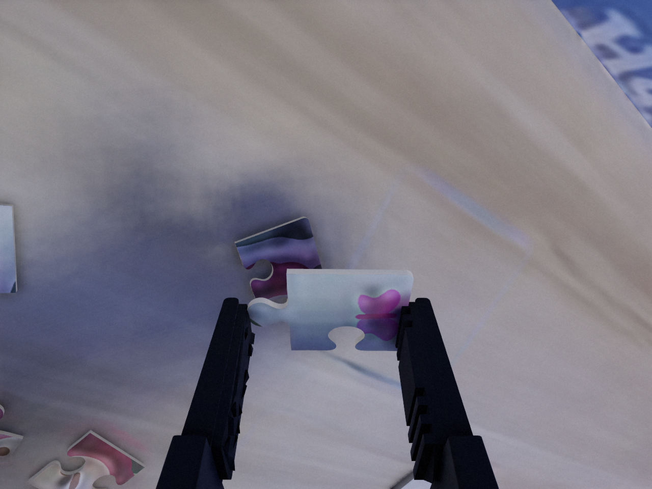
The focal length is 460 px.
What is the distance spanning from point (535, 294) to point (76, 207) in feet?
0.717

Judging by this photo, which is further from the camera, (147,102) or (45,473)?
(45,473)

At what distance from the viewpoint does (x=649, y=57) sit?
187 mm

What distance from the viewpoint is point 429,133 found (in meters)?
0.186

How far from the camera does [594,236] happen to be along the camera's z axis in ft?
0.803

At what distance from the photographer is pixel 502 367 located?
10.11 inches

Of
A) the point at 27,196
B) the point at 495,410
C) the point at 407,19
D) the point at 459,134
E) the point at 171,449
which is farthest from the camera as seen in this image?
the point at 495,410

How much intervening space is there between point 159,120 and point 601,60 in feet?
0.632

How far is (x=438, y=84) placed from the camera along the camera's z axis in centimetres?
18.0

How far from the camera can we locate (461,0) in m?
0.171

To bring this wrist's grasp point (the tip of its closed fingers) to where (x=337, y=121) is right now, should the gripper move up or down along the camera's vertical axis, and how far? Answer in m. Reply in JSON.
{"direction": "up", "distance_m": 0.066}

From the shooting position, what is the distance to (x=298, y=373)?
0.207m

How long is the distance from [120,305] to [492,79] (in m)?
0.170

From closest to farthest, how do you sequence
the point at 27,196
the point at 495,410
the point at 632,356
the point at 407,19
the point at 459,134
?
the point at 27,196 → the point at 407,19 → the point at 459,134 → the point at 495,410 → the point at 632,356

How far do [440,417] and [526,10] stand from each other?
166 millimetres

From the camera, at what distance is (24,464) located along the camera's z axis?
0.576 feet

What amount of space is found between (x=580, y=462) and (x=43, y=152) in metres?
0.374

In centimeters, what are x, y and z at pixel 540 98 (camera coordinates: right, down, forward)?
(9.3, -6.4, 20.0)

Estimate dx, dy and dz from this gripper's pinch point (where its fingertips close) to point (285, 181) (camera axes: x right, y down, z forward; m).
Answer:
(-0.015, -0.043, 0.052)

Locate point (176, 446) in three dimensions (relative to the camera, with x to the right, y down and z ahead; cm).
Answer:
(-2.7, 3.6, 8.2)

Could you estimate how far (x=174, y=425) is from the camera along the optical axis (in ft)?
0.634

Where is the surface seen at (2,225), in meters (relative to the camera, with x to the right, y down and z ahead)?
(-0.100, -0.006, 0.142)

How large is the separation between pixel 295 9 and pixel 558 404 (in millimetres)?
275

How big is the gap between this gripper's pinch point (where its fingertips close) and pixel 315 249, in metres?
0.067

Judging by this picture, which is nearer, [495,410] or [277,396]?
[277,396]

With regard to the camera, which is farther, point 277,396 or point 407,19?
point 277,396

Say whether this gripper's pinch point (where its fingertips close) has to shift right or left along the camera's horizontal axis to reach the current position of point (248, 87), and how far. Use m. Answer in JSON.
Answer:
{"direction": "left", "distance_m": 0.026}
